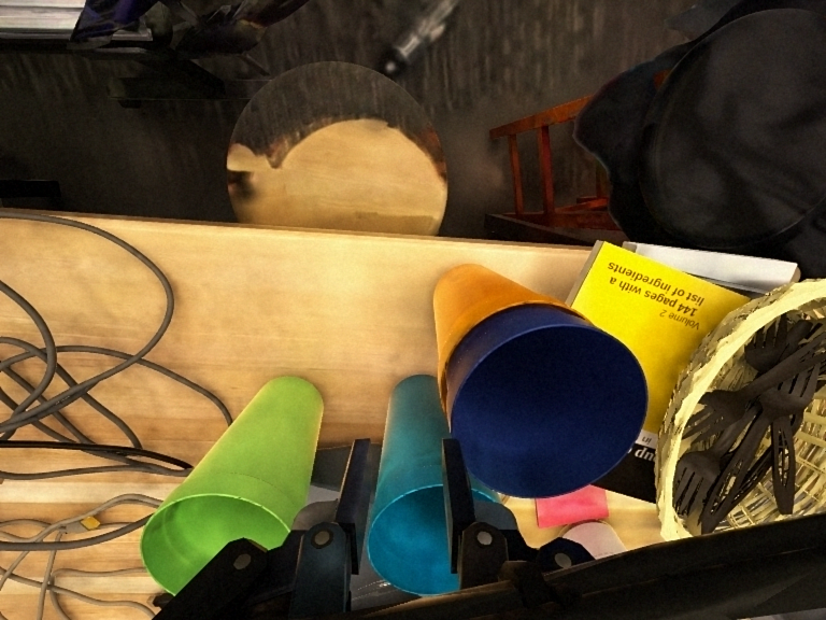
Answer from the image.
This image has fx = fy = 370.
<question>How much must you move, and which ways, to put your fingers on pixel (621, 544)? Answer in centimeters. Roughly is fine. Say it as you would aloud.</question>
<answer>Twenty-two centimetres right / twenty-six centimetres down / seventeen centimetres forward</answer>
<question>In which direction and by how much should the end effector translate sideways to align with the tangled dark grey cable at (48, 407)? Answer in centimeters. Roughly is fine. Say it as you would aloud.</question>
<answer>Twenty-six centimetres left</answer>
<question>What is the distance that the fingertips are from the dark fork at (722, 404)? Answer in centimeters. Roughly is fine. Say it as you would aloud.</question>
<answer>Twenty-six centimetres</answer>
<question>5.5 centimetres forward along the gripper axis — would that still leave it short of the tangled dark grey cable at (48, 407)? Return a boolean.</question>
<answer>True</answer>
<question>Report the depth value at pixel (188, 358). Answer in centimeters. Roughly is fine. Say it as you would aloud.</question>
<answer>Thirty-three centimetres</answer>
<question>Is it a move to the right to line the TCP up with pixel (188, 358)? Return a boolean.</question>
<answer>False</answer>
